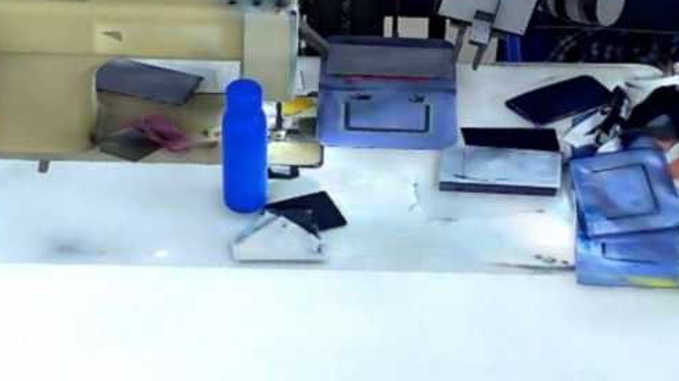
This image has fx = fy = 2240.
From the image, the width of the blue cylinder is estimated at 0.06 m.
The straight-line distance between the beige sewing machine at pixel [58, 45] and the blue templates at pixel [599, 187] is 0.78 m.
